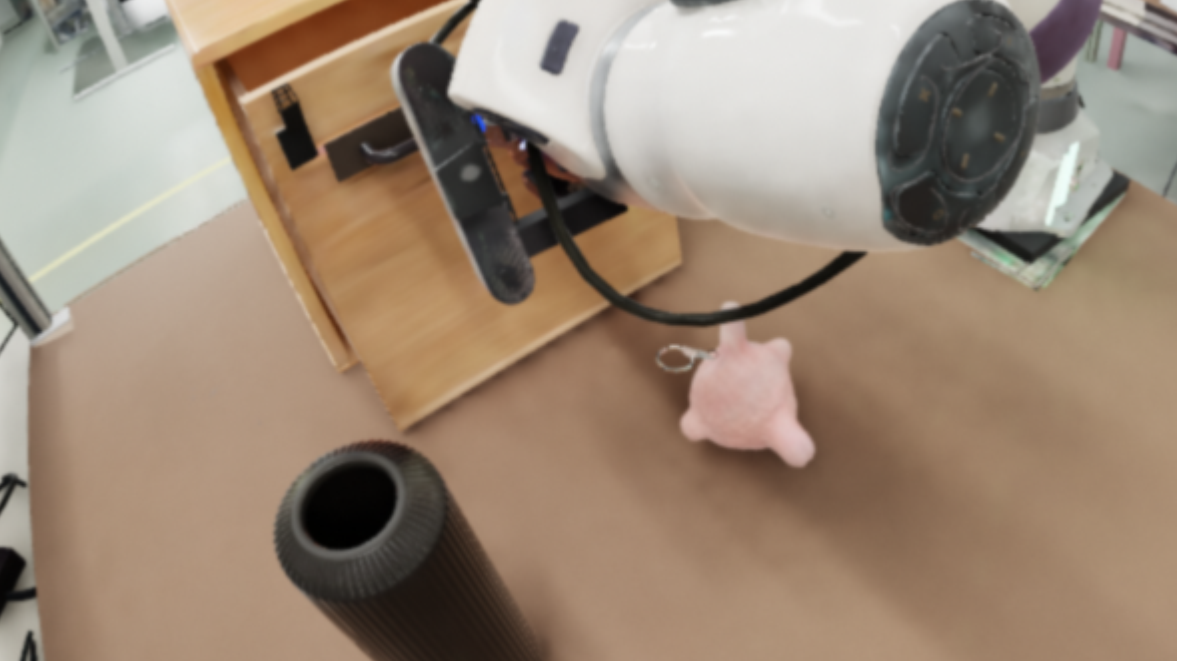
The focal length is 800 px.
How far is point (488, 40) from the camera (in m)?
0.270
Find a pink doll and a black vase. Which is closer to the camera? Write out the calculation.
Pink doll: pixel (746, 406), depth ~ 54.5 cm
Black vase: pixel (390, 556), depth ~ 33.2 cm
Compare the depths: 33.2 < 54.5
Closer to the camera: black vase
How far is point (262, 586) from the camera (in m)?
0.552
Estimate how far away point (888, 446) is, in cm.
58.8
